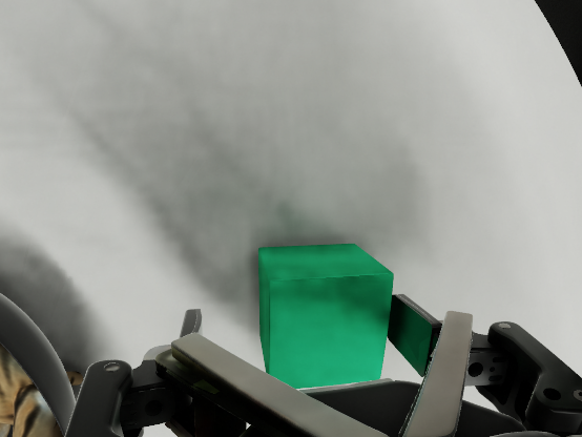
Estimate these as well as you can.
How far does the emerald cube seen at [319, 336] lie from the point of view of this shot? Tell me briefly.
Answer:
Roughly 15.4 cm from the viewpoint.
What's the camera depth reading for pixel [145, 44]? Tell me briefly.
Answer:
Estimated at 16.9 cm.
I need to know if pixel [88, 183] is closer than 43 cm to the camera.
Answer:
yes
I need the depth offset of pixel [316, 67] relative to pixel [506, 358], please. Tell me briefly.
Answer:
7.0 cm behind.
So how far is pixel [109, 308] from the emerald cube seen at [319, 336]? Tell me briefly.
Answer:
roughly 12.0 cm
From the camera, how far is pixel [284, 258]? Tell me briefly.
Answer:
17.5 cm or so.
